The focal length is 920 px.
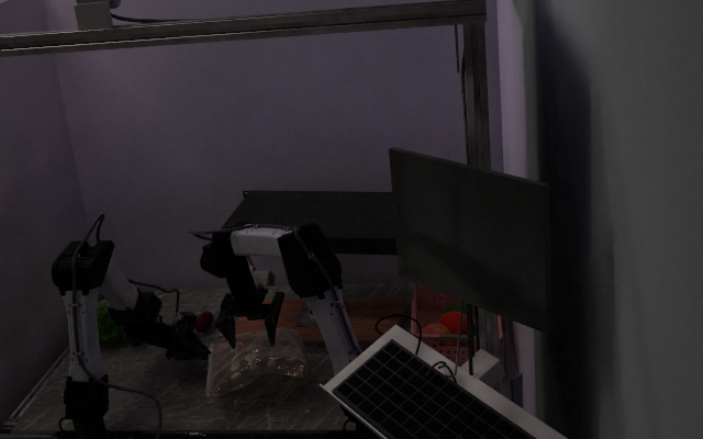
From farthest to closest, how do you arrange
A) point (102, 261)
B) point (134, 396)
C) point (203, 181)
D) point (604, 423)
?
point (203, 181)
point (134, 396)
point (102, 261)
point (604, 423)

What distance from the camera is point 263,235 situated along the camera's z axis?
73.22 inches

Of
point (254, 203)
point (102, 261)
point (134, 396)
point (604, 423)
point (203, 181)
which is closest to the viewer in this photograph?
point (604, 423)

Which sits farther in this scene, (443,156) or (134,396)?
(443,156)

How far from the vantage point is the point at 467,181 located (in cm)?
125.1

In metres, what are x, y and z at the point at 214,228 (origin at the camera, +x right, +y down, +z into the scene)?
(-0.387, 0.026, 2.597)

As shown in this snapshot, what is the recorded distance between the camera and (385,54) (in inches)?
92.18

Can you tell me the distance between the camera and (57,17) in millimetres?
2430

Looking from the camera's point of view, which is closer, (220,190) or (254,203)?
(254,203)

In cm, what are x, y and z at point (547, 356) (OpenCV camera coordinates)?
(51.0, 35.6, 239.0)

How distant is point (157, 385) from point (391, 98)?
0.93 metres

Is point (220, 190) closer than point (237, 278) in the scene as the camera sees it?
No

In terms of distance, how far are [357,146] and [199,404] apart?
0.80 m

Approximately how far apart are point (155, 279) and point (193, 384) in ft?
1.93

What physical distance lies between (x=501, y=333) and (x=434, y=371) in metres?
0.69

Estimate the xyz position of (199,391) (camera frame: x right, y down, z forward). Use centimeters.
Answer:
(-35.6, 40.2, 214.9)

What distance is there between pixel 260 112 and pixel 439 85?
1.580ft

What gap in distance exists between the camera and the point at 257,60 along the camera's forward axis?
2396 mm

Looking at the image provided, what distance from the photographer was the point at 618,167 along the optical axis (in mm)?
1096

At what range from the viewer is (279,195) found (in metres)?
2.39

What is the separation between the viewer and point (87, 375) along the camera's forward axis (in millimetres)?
1923

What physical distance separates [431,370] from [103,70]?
1452 millimetres

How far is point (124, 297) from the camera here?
208.1 cm
